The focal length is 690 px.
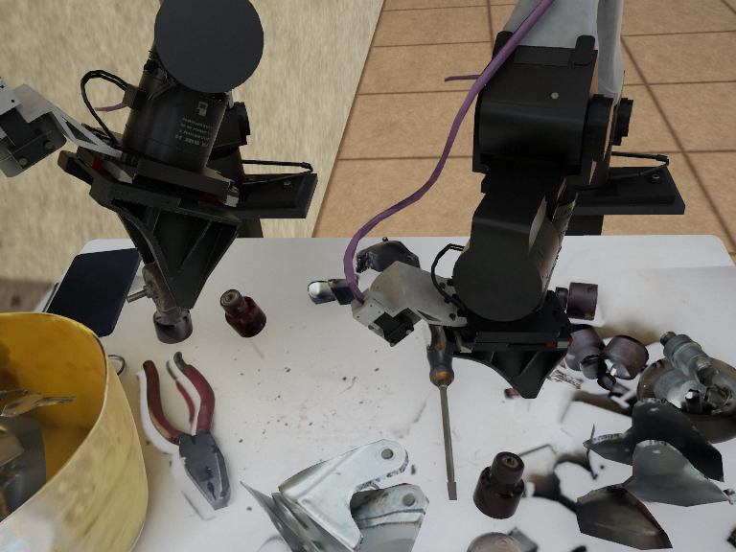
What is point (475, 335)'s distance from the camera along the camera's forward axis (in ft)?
1.686

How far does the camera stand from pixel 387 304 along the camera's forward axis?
523 mm

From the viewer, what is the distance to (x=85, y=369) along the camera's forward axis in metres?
0.572

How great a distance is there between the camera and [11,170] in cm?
40.6

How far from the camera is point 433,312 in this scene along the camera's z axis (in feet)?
1.713

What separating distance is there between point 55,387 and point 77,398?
0.068ft

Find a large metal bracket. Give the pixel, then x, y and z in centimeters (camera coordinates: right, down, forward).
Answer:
(330, 518), at (-2.4, 15.3, 43.7)

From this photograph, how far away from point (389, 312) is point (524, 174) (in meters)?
0.142

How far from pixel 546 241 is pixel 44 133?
0.307m

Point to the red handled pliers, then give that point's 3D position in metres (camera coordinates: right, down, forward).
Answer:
[196,467], at (-0.140, 0.156, 0.566)

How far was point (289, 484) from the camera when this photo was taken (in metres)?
0.480

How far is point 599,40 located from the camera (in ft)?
2.193

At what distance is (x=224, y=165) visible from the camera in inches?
34.38

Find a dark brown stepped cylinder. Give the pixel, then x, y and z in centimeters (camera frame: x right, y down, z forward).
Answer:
[491,497], at (9.0, 16.1, 50.4)

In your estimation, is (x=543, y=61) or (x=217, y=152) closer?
(x=543, y=61)

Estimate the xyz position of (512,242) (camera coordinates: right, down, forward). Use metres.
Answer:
(0.086, -0.020, 0.411)

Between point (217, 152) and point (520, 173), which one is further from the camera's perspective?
point (217, 152)

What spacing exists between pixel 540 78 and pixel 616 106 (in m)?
0.334

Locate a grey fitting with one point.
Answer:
(679,351)

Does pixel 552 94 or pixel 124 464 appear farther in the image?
pixel 124 464

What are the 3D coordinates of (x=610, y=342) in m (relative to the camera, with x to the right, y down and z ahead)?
(0.214, 0.059, 0.611)
